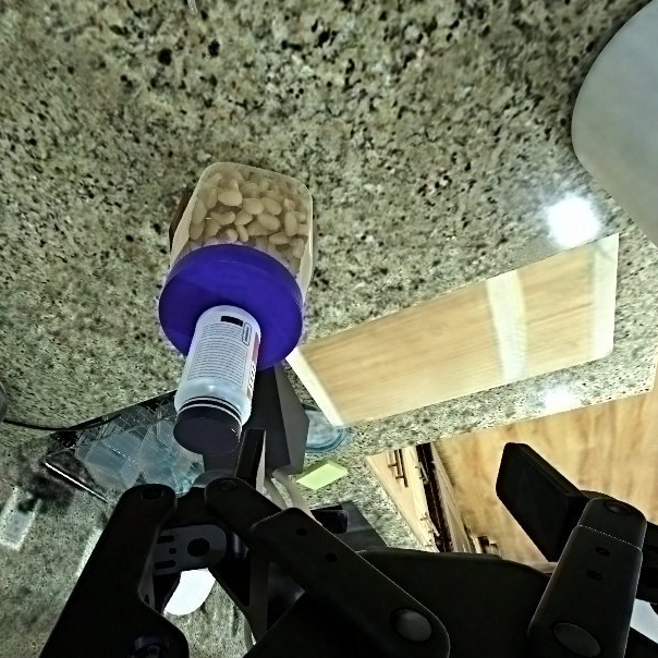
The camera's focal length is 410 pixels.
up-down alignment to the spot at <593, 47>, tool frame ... 0.223 m up
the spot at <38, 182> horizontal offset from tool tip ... 0.303 m to the left
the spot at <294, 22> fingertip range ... 0.342 m
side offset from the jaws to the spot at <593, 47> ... 0.190 m to the right
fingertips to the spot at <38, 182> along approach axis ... 0.299 m
